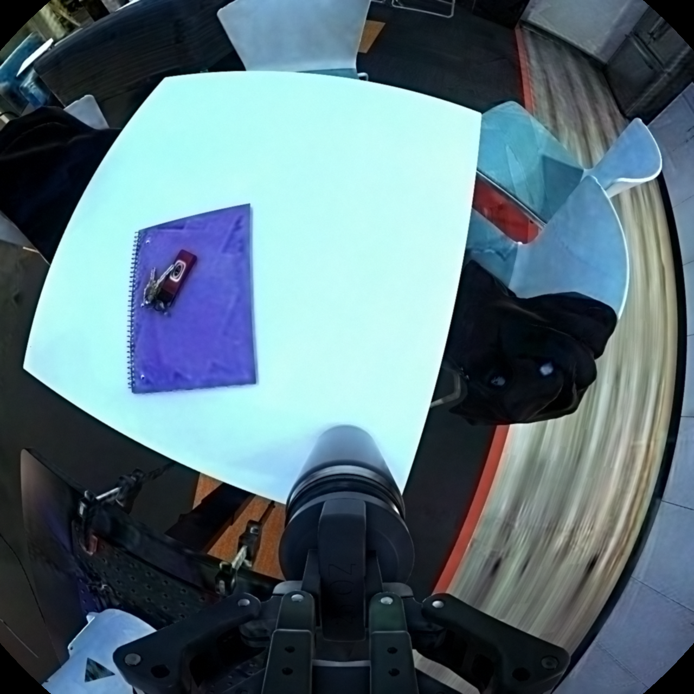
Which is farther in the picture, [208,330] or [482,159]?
[482,159]

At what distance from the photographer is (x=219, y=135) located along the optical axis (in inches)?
17.77

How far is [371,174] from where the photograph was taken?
44.0 centimetres

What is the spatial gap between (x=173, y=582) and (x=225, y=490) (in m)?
0.412

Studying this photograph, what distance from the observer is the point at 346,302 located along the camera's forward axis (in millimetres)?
415

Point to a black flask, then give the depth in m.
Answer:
[357,445], 0.260 m

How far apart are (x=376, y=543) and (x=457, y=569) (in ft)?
4.290

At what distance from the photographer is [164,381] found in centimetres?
39.1

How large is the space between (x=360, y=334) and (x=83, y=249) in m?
0.543

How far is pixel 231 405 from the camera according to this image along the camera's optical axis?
39.8cm

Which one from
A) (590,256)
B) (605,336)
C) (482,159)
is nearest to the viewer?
(605,336)

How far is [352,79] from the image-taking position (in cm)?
47.1

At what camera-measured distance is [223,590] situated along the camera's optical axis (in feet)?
0.775

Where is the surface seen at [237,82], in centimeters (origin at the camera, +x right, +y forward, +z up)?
(-23.1, 47.1, 56.0)

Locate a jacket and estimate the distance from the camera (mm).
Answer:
[490,340], 472 mm

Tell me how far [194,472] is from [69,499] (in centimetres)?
87.6

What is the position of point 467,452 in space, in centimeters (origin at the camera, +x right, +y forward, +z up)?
(46.4, 110.2, -40.5)

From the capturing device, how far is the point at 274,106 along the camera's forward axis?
46.0 cm

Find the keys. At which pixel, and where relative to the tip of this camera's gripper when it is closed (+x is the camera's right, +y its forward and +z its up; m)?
(169, 287), offset (-0.254, 0.266, 0.197)

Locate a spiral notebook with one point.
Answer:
(191, 342)

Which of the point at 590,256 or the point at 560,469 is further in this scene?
the point at 560,469
